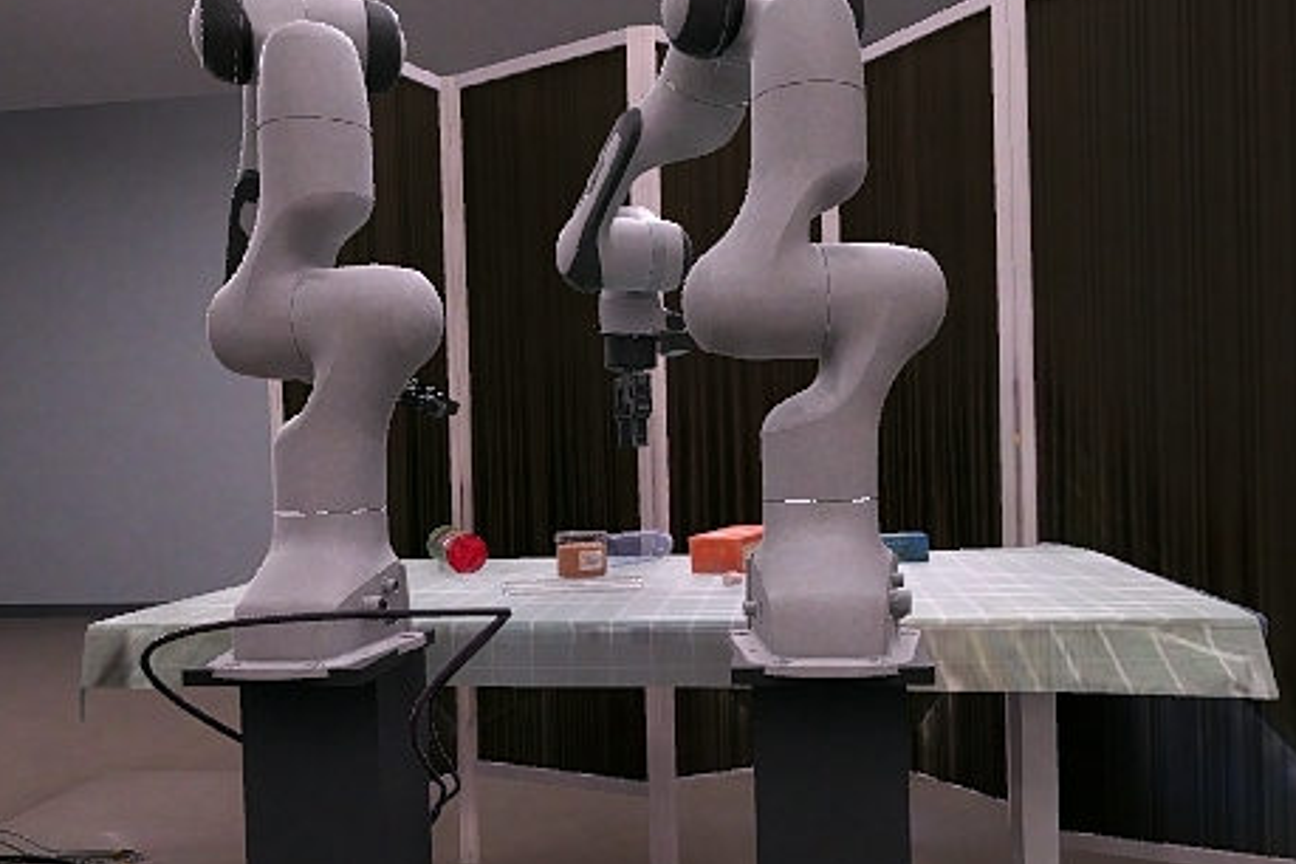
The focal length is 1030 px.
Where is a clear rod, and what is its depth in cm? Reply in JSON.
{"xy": [526, 588], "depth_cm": 143.7}
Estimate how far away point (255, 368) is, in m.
1.058
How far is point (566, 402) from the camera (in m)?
2.164
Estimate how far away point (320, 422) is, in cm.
101.4
